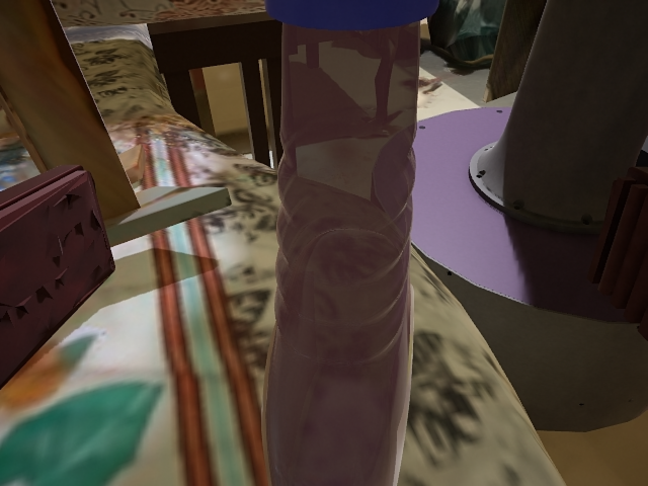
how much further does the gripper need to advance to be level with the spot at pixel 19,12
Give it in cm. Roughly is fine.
15 centimeters

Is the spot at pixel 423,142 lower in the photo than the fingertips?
no

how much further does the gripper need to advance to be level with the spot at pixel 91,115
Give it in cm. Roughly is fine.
17 centimeters

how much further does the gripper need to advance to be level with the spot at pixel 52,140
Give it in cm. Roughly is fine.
16 centimeters

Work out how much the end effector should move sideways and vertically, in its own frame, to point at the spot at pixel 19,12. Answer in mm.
160 millimeters left, 40 millimeters up

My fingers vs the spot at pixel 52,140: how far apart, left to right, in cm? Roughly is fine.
17 centimeters left

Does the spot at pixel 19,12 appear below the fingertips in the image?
no

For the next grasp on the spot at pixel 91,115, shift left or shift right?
left

